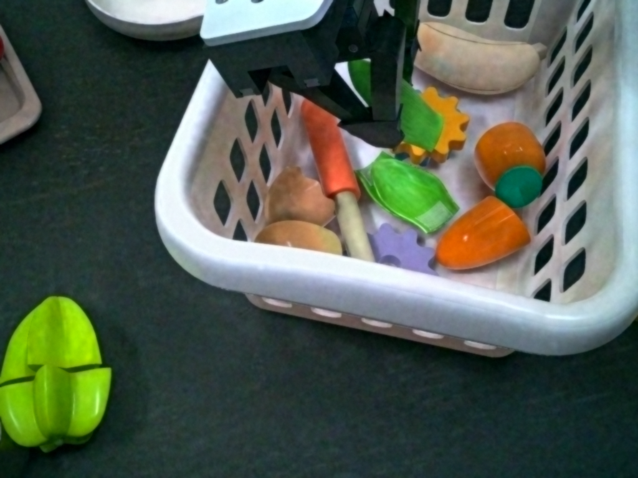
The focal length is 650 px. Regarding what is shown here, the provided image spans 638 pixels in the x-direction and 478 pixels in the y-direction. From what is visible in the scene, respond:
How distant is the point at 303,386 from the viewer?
340 mm

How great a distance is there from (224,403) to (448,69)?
241mm

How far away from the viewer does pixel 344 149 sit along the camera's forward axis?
381 millimetres

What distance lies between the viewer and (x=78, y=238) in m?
0.38

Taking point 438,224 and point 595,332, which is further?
point 438,224

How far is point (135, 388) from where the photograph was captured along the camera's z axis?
1.115 feet

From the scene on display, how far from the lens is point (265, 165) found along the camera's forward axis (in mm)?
408

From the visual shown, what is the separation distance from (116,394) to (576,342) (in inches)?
8.91

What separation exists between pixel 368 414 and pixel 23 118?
0.914ft

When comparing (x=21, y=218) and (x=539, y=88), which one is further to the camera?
(x=539, y=88)

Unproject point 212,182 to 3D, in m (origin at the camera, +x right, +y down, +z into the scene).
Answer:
(-0.048, -0.025, 0.292)

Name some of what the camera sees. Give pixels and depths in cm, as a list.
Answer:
- green toy (403, 192): 38.6 cm
- toy banana (458, 51): 40.2 cm

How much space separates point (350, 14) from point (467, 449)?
0.715 ft

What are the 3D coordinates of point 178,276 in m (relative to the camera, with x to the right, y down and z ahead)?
(-0.080, 0.021, 0.371)

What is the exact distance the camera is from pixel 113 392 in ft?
1.11

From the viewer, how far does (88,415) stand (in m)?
0.30

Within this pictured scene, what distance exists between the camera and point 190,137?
10.83 inches

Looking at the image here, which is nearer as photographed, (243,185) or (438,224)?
(243,185)
